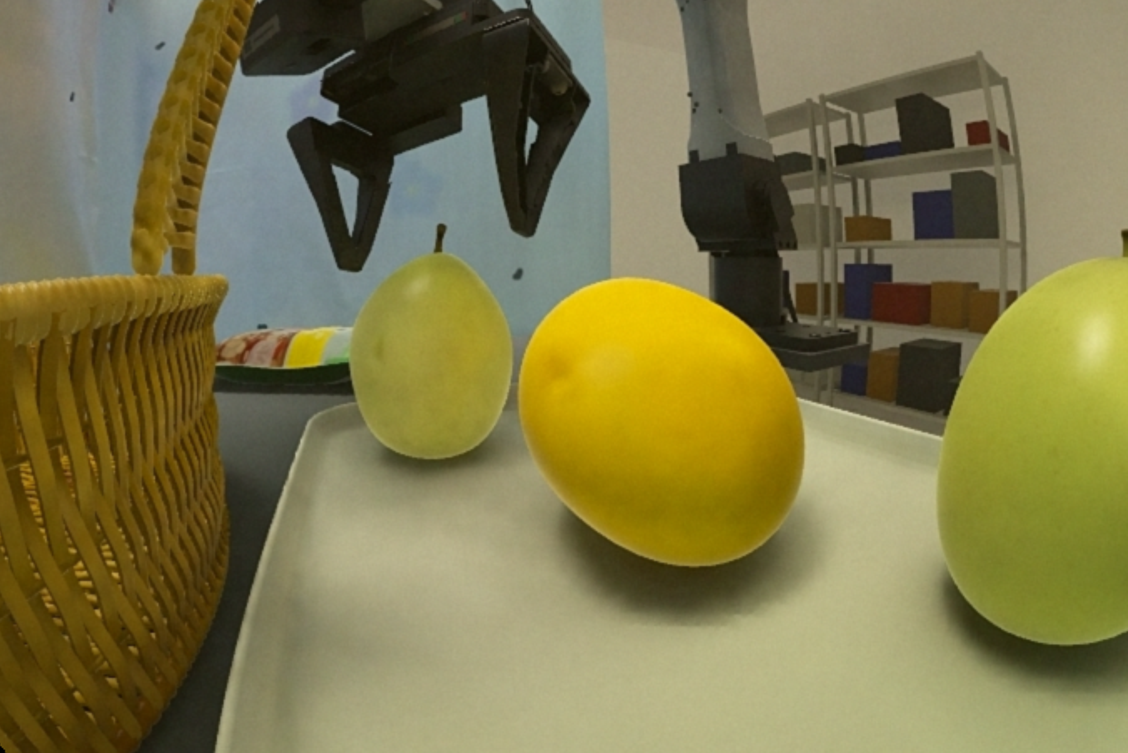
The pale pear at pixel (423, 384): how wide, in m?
0.070 m
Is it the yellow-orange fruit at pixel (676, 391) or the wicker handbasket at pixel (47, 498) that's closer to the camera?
the wicker handbasket
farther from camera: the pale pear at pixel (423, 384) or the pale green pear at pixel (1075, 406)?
the pale pear
